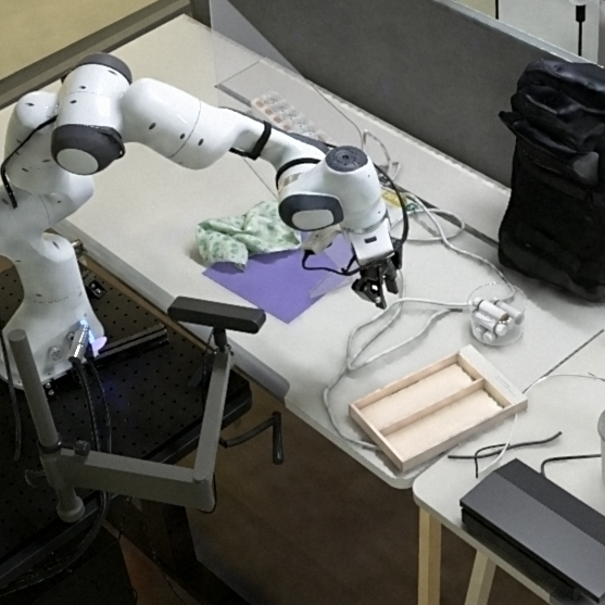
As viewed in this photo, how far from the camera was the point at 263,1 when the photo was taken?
3.669 m

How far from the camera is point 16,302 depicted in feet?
10.157

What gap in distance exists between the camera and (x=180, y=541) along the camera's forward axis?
3377mm

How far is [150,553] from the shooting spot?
3483mm

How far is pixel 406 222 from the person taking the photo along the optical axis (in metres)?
2.574

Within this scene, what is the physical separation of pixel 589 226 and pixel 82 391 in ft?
3.367

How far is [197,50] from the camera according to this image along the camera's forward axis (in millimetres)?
3846

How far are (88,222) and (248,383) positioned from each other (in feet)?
2.358

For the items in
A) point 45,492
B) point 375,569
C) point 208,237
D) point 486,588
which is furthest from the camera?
point 375,569

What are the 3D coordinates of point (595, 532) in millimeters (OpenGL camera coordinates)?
(486, -382, -2498)

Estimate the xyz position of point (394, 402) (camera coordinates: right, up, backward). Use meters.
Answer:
(0.174, -0.188, -2.830)

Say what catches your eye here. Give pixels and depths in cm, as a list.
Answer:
- wooden tray [470,383]: 281.5 cm
- green cloth [261,222]: 322.0 cm
- black bag [580,192]: 285.9 cm
- dark grey box [544,524]: 251.9 cm

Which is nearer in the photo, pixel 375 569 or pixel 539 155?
pixel 539 155

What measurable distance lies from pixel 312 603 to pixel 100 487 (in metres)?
1.002

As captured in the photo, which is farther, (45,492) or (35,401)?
(45,492)

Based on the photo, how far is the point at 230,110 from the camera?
8.341ft

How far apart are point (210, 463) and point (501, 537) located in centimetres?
50.5

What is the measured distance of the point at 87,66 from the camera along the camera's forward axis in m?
2.474
